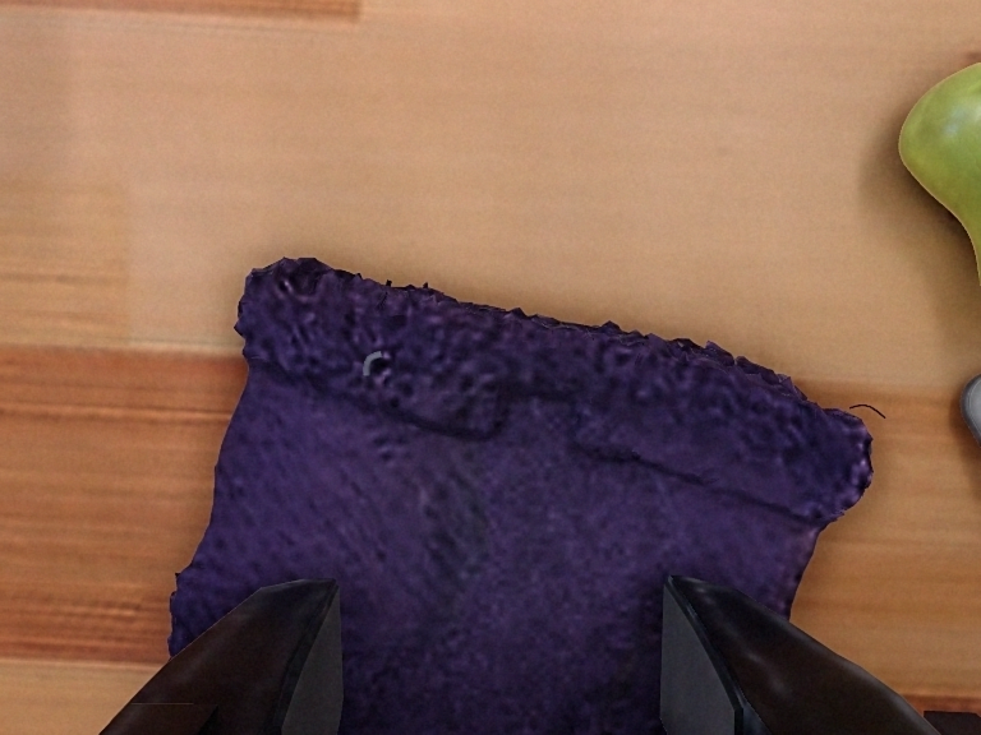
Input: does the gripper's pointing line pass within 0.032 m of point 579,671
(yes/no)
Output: Yes.
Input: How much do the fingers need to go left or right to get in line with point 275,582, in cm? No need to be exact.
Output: Left 4 cm.
